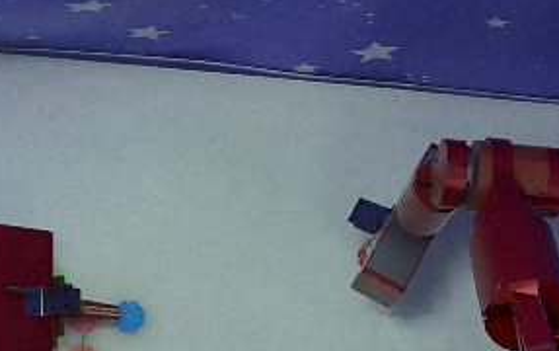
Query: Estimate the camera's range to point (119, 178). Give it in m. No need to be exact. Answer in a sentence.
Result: The camera is separated from point (119, 178) by 1.6m.
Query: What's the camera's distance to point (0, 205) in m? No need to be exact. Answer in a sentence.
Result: The estimated depth of point (0, 205) from the camera is 1.5m.
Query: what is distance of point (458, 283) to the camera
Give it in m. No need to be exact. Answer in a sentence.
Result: The distance between the camera and point (458, 283) comes out to 1.6m.
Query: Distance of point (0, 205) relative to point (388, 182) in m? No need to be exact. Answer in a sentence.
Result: The Euclidean distance from point (388, 182) to point (0, 205) measures 0.4m.
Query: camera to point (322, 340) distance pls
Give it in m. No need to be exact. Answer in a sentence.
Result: The distance from the camera to point (322, 340) is 1.5m.
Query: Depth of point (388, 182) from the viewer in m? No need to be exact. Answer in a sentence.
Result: The estimated depth of point (388, 182) from the camera is 1.6m.
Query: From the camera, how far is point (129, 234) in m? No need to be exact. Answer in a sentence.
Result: The distance between the camera and point (129, 234) comes out to 1.5m.
